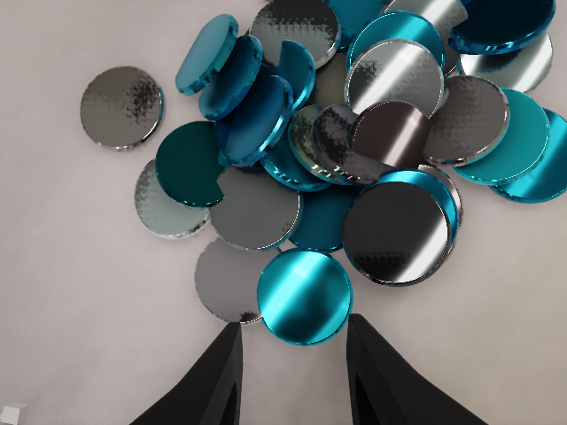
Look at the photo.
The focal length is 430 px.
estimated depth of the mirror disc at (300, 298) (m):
0.118
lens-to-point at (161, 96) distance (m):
0.131
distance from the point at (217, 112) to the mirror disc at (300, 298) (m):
0.057
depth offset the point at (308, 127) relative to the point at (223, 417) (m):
0.020
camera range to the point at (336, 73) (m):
0.125
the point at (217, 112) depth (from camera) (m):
0.121
